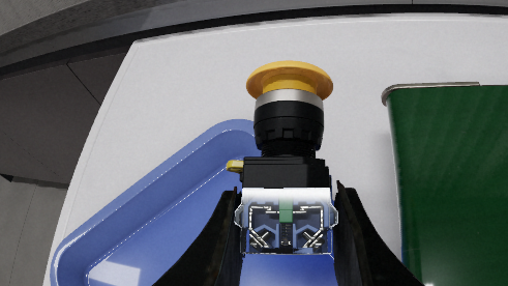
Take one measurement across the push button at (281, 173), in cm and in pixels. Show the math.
Actual size ≈ 7.0 cm
Endpoints: (277, 61), (284, 254)
Size in the image = √((284 − 277)² + (254 − 61)²) = 193 px
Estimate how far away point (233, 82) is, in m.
0.35
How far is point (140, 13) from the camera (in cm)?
40.1
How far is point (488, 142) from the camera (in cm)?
18.5
